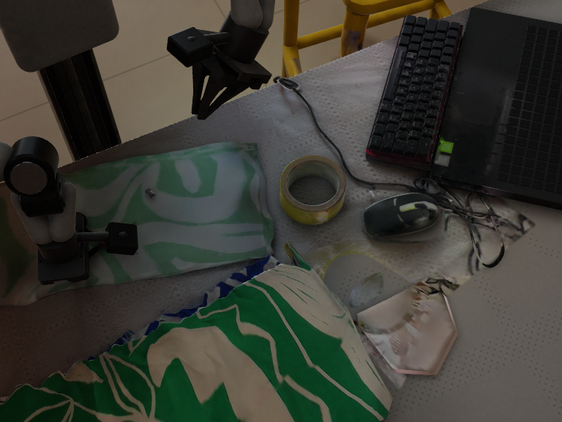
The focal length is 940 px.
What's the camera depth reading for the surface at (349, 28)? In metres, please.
Approximately 1.67 metres.
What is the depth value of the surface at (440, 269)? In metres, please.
Approximately 1.41 metres.
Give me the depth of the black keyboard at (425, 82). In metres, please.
Approximately 1.55 metres.
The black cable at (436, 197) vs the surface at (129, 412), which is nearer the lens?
The surface at (129, 412).
